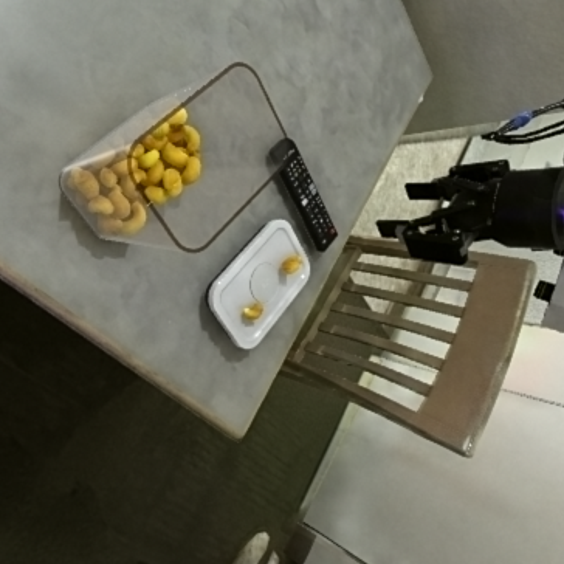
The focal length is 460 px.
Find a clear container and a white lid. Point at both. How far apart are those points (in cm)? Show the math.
Clear container: at (116, 211), depth ≈ 38.7 cm
White lid: at (257, 268), depth ≈ 58.1 cm
Gap across the image ≈ 14.2 cm
Depth gap = 58.1 - 38.7 = 19.4 cm
Straight-line distance = sqrt(gap across the image^2 + depth gap^2) = sqrt(14.2^2 + 19.4^2) = 24.0 cm
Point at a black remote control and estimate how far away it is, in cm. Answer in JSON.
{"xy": [309, 211], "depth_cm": 64.5}
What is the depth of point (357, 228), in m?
2.036
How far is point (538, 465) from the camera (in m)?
1.573
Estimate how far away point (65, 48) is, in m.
0.443
